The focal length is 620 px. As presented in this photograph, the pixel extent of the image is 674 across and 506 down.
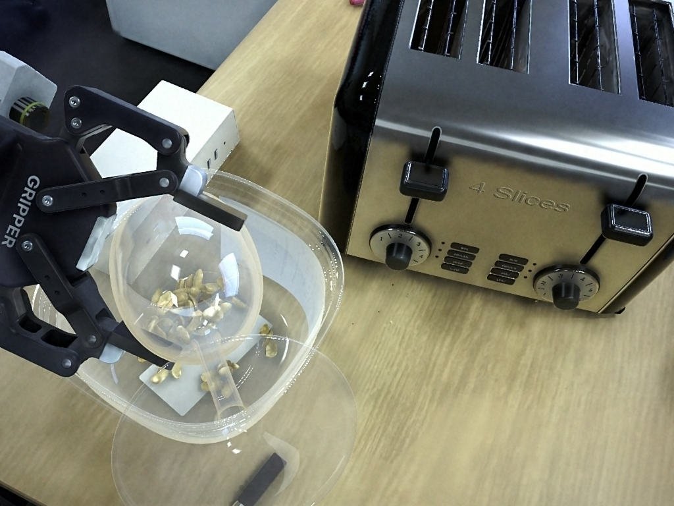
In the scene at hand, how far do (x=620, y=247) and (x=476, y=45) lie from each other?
0.184m

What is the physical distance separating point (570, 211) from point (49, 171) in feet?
1.110

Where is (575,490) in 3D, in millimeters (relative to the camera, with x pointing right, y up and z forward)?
(179, -178, 466)

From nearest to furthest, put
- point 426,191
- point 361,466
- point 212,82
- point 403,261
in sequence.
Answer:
point 426,191
point 361,466
point 403,261
point 212,82

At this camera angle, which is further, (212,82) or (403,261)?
(212,82)

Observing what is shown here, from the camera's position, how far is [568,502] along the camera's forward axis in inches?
18.12

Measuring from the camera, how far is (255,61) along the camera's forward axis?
696 mm

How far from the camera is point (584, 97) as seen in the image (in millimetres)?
430

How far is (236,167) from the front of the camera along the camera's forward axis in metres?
0.607

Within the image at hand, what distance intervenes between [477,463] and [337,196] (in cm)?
23.0

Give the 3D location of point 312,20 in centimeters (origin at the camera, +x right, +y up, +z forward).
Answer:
(-3.0, 27.9, 74.7)

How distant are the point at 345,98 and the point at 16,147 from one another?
212 millimetres

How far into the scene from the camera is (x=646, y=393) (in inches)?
20.36

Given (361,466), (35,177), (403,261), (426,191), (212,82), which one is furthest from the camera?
(212,82)

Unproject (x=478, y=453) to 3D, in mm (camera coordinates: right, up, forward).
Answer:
(108, -153, 474)

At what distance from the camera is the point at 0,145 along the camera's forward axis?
11.60 inches

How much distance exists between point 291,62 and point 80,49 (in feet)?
4.304

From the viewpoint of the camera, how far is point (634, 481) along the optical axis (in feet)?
1.557

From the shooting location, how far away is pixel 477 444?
1.567ft

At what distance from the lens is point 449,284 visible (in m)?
0.557

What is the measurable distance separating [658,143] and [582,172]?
0.177ft

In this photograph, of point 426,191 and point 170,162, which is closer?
point 170,162

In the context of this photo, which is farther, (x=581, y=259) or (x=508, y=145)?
(x=581, y=259)
